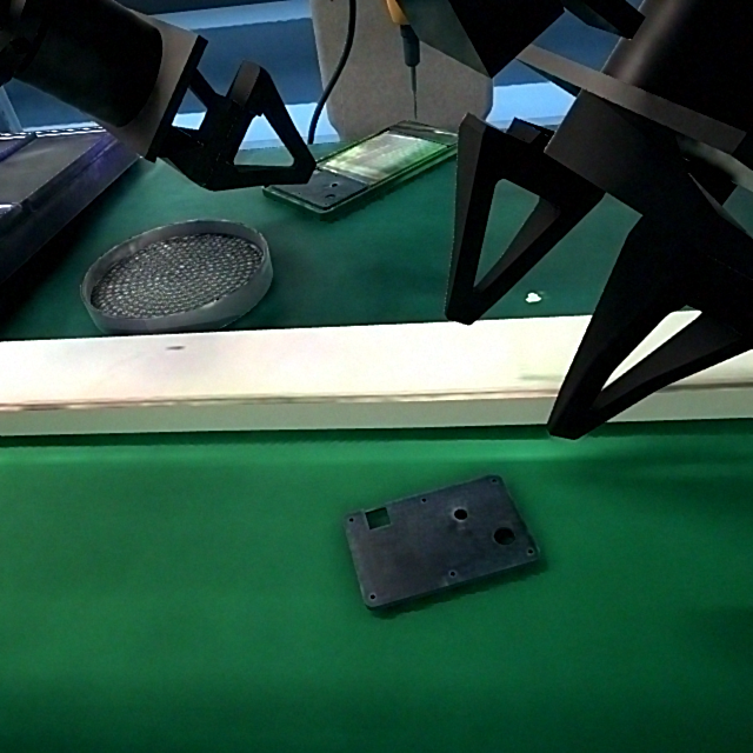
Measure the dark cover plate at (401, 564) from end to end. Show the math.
Real size ≈ 7.0 cm
Endpoints: (354, 564), (521, 516)
Size in the image = √((521 - 354)² + (564 - 516)²) = 174 px
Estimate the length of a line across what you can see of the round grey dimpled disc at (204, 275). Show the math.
Real size ≈ 12.3 cm
Endpoints: (81, 282), (272, 272)
Size in the image = √((272 - 81)² + (282 - 272)²) = 191 px
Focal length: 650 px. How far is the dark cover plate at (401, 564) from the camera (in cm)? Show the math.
Distance from the camera = focal length · real size / size in the image = 650 · 7.0 / 174 = 26.1 cm
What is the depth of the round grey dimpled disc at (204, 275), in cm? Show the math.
Distance from the camera = focal length · real size / size in the image = 650 · 12.3 / 191 = 41.9 cm
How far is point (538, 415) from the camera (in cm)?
30.4
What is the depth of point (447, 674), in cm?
22.4
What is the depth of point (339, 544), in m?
0.27
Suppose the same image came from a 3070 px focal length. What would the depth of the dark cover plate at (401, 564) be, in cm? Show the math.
Distance from the camera = focal length · real size / size in the image = 3070 · 7.0 / 174 = 123.5 cm
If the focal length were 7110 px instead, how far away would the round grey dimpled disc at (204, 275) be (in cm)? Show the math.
Distance from the camera = focal length · real size / size in the image = 7110 · 12.3 / 191 = 457.9 cm
